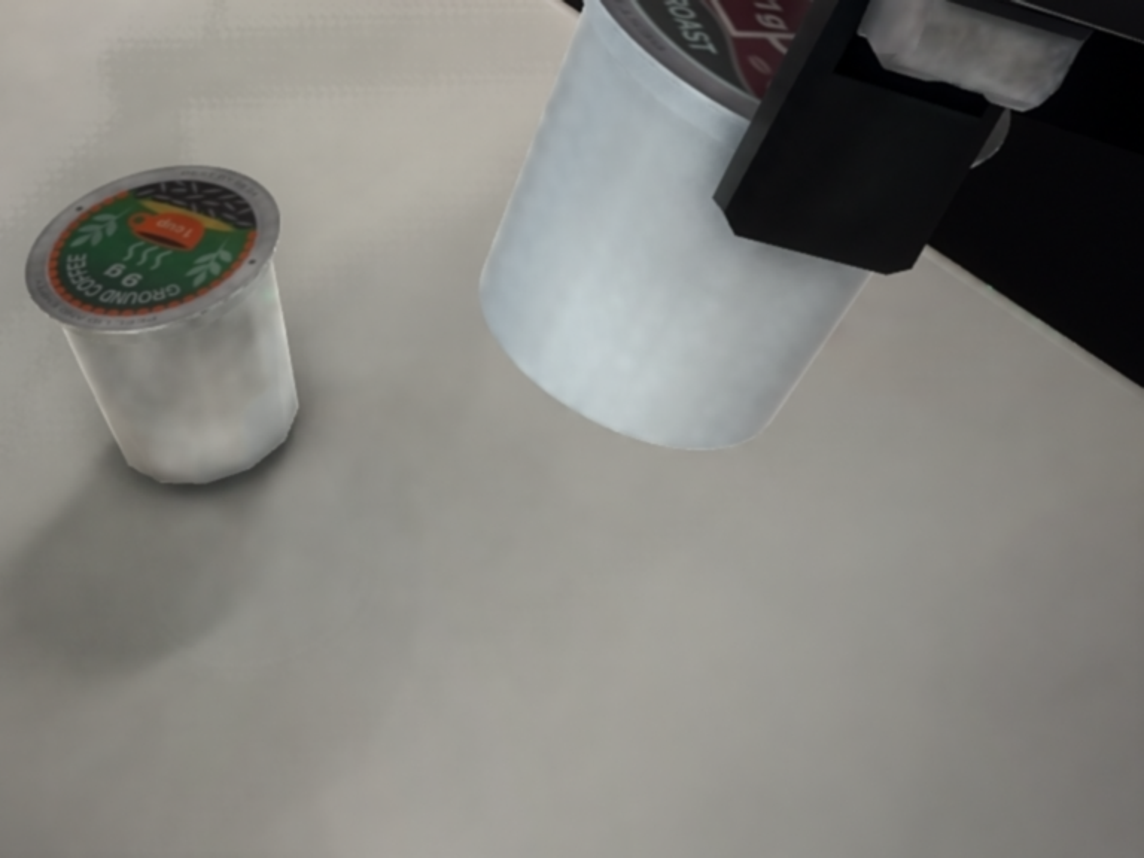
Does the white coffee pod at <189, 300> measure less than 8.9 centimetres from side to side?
Yes.

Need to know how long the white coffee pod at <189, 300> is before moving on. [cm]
Best guess, 6.2 centimetres.

